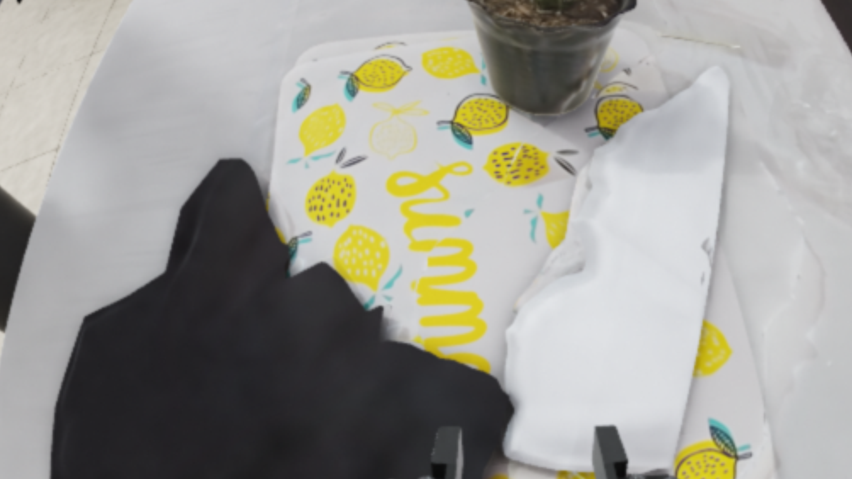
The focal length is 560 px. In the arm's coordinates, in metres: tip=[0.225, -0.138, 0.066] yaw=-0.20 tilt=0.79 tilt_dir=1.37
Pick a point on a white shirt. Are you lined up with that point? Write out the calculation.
White shirt: pixel (644, 272)
Going straight down, the gripper lands at: (514, 475)
Gap right in the image ≈ 0.077 m
Gap up in the image ≈ 0.117 m
Image right, in the arm's axes = (cos(yaw), sin(yaw)) = (cos(-0.20), sin(-0.20)) = (0.980, -0.199)
Image up, in the arm's axes = (-sin(yaw), cos(yaw)) = (0.199, 0.980)
Move = gap right × image right + gap up × image up = 0.077 × (0.980, -0.199) + 0.117 × (0.199, 0.980) = (0.099, 0.099) m
Goal = tip + move = (0.225, -0.138) + (0.099, 0.099) = (0.324, -0.039) m
Length of the move = √(0.099² + 0.099²) = 0.140 m
Lined up (within 0.02 m)? 0.140 ≥ 0.02, so no
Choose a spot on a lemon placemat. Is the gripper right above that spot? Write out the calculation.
Lemon placemat: pixel (409, 38)
Going straight down, the gripper lands at: (514, 475)
Gap right in the image ≈ -0.084 m
Gap up in the image ≈ 0.337 m
Image right, in the arm's axes = (cos(yaw), sin(yaw)) = (cos(-0.20), sin(-0.20)) = (0.980, -0.199)
Image up, in the arm's axes = (-sin(yaw), cos(yaw)) = (0.199, 0.980)
Move = gap right × image right + gap up × image up = -0.084 × (0.980, -0.199) + 0.337 × (0.199, 0.980) = (-0.015, 0.347) m
Goal = tip + move = (0.225, -0.138) + (-0.015, 0.347) = (0.210, 0.209) m
Length of the move = √((-0.015)² + 0.347²) = 0.347 m
Lined up (within 0.02 m)? 0.347 ≥ 0.02, so no
